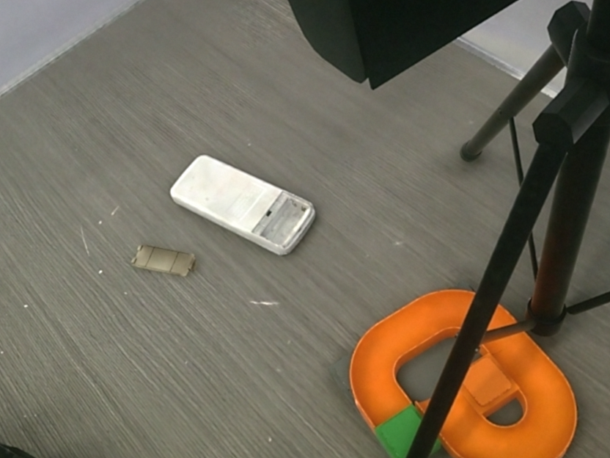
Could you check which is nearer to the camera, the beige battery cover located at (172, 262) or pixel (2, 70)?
The beige battery cover located at (172, 262).

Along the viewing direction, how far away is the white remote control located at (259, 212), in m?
0.608 m.

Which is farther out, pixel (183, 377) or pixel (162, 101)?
Pixel (162, 101).

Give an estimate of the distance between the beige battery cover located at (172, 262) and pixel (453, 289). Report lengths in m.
0.244 m.

